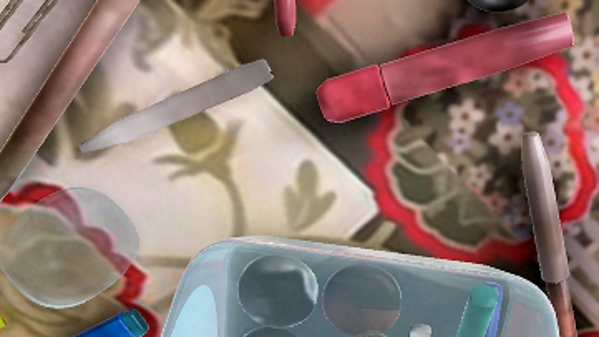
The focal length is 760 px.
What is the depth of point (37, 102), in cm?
22.6
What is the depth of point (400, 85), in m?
0.222
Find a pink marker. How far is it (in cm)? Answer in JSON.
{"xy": [478, 57], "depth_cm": 21.9}
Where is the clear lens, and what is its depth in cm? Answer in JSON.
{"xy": [68, 258], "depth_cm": 25.3}
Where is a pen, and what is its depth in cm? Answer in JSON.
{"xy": [15, 146], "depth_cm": 23.2}
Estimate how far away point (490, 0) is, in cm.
21.4
